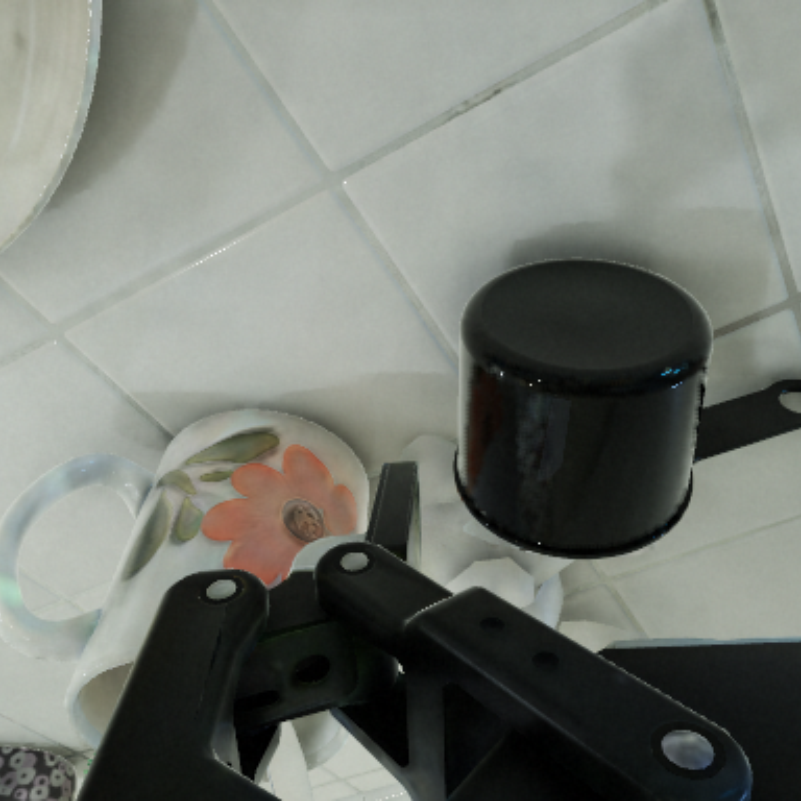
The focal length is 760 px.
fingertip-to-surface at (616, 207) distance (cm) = 9.6
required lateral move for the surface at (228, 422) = left
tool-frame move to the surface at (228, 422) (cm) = left: 11.6, then down: 2.4, then forward: 9.8
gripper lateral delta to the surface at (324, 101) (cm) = left: 7.0
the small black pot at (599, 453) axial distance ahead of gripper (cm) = 2.4
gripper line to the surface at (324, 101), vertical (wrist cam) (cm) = up: 8.1
